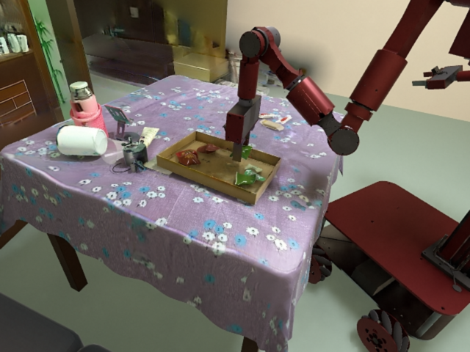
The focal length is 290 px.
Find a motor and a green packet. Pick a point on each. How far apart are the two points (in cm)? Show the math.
Motor: pixel (131, 149), depth ~ 80.2 cm
Green packet: pixel (252, 179), depth ~ 78.4 cm
Difference in the image plane ~ 34.6 cm
Depth difference = 80.2 - 78.4 = 1.8 cm
Straight-line distance = sqrt(difference in the image plane**2 + depth difference**2) = sqrt(34.6**2 + 1.8**2) = 34.6 cm
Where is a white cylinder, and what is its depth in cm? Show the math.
Location: (91, 141)
Edges: (79, 154), (82, 126)
Span in pixels = sqrt((82 - 79)**2 + (154 - 126)**2) = 28 px
True span ~ 8.1 cm
Distance from the camera = focal length * true span / span in pixels = 290 * 8.1 / 28 = 83.9 cm
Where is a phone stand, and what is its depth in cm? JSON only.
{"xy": [120, 122], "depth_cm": 91.6}
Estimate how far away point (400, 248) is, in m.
1.164
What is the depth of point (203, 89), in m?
1.326
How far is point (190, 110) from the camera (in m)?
1.179
